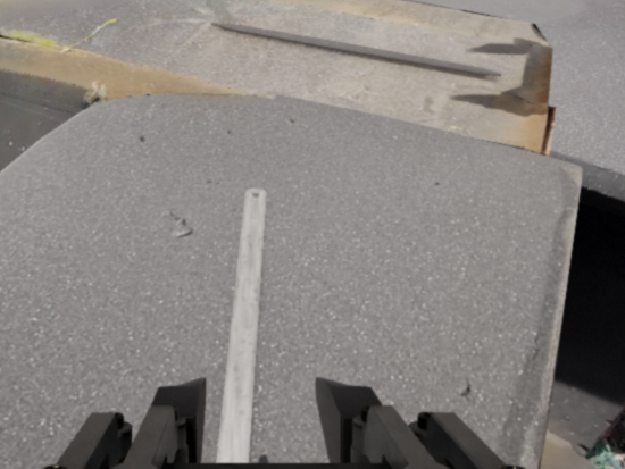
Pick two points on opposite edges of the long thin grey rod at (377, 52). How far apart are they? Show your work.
Actual span ≈ 24.8 cm
Endpoints: (211, 23), (501, 74)
Span in pixels = √((501 − 211)² + (74 − 23)²) = 294 px
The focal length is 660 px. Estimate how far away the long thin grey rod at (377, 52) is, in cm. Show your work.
Depth = focal length × actual span ÷ span in pixels = 660 × 24.8 ÷ 294 = 55.7 cm
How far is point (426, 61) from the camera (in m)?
0.533
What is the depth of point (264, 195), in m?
0.411
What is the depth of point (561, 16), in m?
1.106
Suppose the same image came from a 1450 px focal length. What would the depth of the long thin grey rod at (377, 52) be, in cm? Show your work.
Depth = focal length × actual span ÷ span in pixels = 1450 × 24.8 ÷ 294 = 122.3 cm
